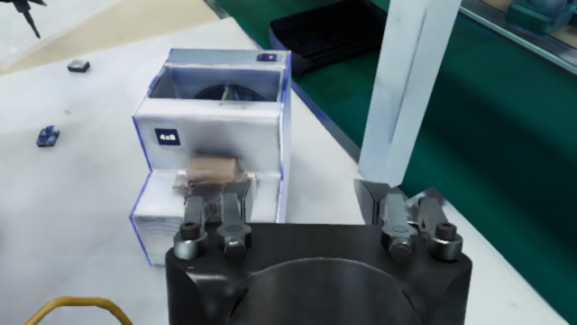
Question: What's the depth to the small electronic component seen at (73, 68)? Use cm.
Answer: Around 61.4 centimetres

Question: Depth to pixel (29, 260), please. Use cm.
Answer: Around 40.4 centimetres

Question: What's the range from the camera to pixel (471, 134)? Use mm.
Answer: Around 539 millimetres

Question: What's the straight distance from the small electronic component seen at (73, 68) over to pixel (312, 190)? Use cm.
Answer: Around 42.9 centimetres

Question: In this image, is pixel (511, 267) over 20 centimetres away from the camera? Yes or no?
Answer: Yes

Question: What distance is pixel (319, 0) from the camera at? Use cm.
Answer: Around 80.5 centimetres

